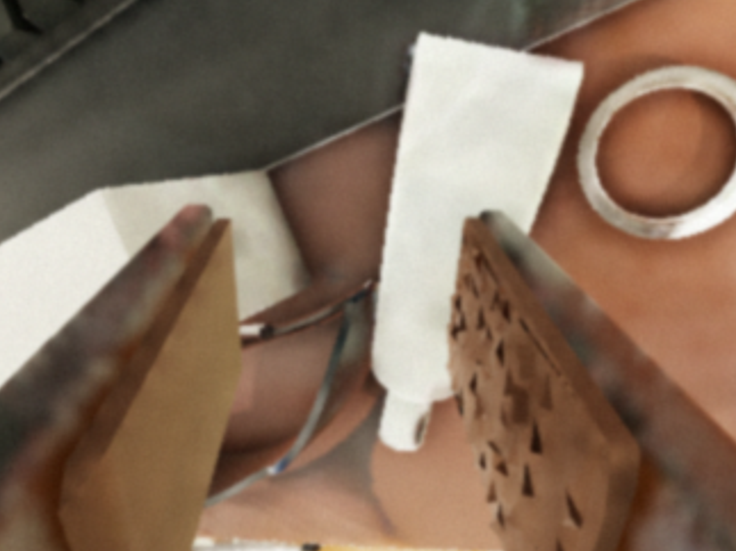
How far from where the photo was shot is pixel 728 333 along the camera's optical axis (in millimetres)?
162

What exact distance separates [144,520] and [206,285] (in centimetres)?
2.6

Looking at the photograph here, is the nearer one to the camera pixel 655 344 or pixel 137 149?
pixel 655 344

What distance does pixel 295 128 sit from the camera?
19.3 centimetres

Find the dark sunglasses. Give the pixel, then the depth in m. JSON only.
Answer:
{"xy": [358, 347], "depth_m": 0.190}

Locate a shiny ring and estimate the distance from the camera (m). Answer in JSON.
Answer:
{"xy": [687, 76], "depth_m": 0.142}

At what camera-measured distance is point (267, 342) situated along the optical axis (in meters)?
0.230

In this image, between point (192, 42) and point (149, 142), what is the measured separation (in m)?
0.043

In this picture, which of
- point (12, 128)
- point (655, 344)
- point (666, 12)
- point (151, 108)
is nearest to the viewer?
point (666, 12)

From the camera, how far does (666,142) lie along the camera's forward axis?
0.158m

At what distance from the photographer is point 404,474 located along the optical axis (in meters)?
0.218

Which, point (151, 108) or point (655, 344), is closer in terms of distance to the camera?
point (655, 344)

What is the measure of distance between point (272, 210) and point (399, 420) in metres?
0.087

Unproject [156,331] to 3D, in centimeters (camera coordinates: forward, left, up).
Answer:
(4.9, 1.8, -0.5)

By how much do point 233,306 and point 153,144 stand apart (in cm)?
15.6

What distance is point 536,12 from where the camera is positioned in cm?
15.6

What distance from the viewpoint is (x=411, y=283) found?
0.171 meters

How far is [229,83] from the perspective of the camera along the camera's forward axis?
191mm

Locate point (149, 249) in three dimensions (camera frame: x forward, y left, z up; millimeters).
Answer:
(61, 24, 3)
